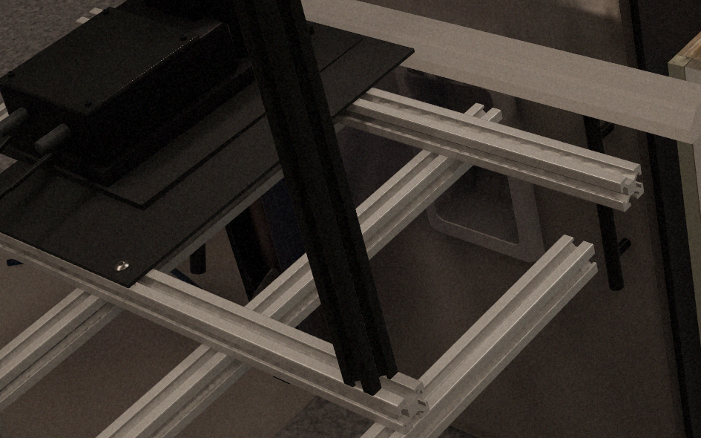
depth reading for point <105, 128> ... 38.9 in.
point <199, 131> observed depth ... 40.5 in.
farther target (point <323, 345>, point <434, 344>) ... Point <434, 344>.
